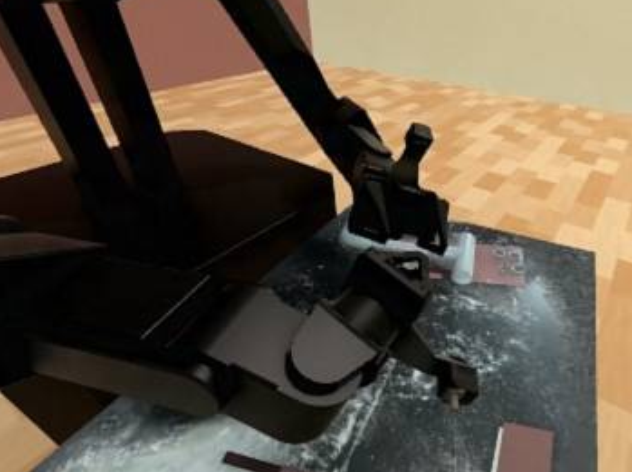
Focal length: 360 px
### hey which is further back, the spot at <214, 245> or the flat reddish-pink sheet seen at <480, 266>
The more distant is the spot at <214, 245>.

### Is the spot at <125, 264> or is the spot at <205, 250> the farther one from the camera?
The spot at <205, 250> is deeper.

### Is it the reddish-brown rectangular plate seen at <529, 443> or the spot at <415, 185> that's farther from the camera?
The spot at <415, 185>, I'd say.

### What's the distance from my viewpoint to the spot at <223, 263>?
633 mm from the camera.

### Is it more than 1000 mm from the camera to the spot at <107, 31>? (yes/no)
no

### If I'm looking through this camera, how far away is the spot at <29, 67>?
Approximately 628 mm.

